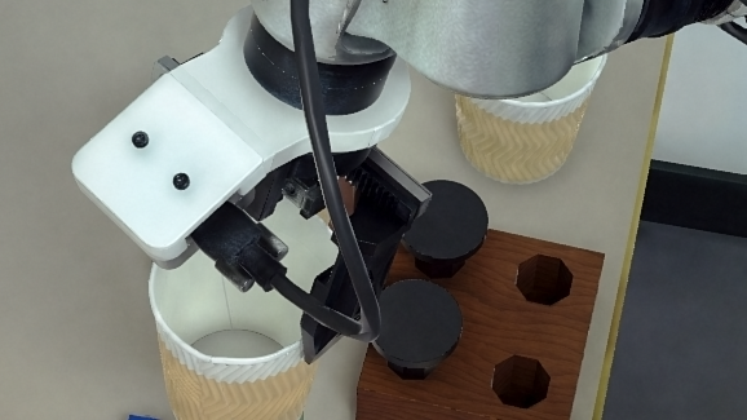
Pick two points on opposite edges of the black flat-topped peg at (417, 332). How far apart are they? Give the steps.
Real size ~ 4.5 cm
Opposite edges: (411, 379), (424, 280)
Size in the image = sqrt((424 - 411)**2 + (379 - 280)**2) = 100 px
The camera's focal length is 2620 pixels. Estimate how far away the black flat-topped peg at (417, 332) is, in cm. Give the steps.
Distance from the camera = focal length * real size / size in the image = 2620 * 4.5 / 100 = 117.9 cm
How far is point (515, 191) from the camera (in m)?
1.23
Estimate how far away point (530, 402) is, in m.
1.17
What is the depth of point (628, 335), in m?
2.07
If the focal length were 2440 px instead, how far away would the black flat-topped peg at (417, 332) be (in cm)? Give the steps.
Distance from the camera = focal length * real size / size in the image = 2440 * 4.5 / 100 = 109.8 cm
